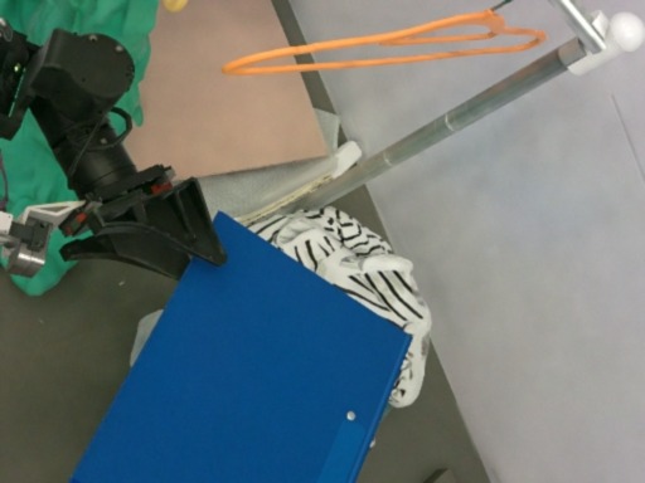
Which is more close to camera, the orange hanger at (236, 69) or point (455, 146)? the orange hanger at (236, 69)
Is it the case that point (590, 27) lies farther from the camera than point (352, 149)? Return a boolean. false
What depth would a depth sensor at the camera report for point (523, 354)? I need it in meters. around 1.3 metres
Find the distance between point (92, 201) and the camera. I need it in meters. around 0.8 metres
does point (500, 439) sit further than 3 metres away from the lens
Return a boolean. false
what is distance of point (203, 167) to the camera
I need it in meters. around 1.3 metres
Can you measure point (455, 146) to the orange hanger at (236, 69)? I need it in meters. around 0.5 metres
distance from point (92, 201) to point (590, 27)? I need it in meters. around 0.4 metres
